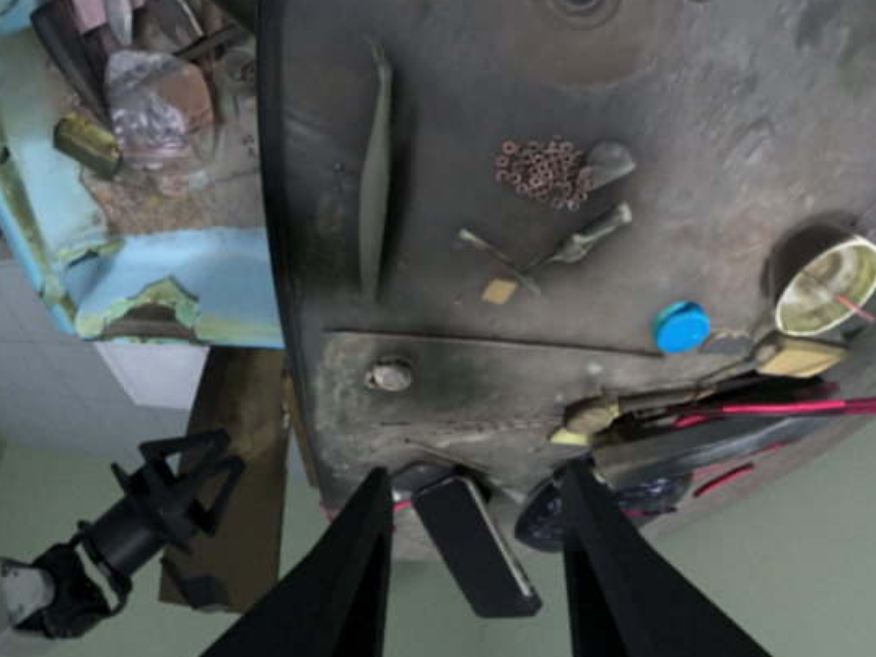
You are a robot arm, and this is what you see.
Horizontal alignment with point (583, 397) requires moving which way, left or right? right
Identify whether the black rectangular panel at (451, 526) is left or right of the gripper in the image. left
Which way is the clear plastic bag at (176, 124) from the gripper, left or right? left
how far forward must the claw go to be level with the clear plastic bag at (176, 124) 155 mm
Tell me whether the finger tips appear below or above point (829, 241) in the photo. below
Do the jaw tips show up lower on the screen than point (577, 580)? no
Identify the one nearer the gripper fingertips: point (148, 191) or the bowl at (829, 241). the bowl at (829, 241)
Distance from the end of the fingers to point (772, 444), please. 280 mm
